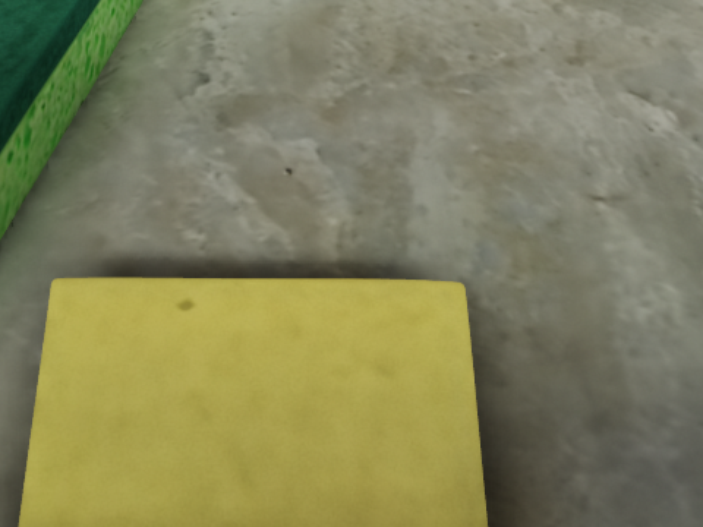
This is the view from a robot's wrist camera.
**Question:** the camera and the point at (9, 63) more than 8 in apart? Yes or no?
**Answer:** No.

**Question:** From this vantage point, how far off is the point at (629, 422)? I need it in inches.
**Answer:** The depth is 4.9 in.

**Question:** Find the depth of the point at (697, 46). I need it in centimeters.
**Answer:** The point at (697, 46) sits about 16.3 cm away.

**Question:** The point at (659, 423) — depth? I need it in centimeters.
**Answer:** 12.6 cm or so.

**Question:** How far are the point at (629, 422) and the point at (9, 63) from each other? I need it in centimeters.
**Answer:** They're about 13.6 cm apart.

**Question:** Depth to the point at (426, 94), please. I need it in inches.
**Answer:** Estimated at 5.9 in.

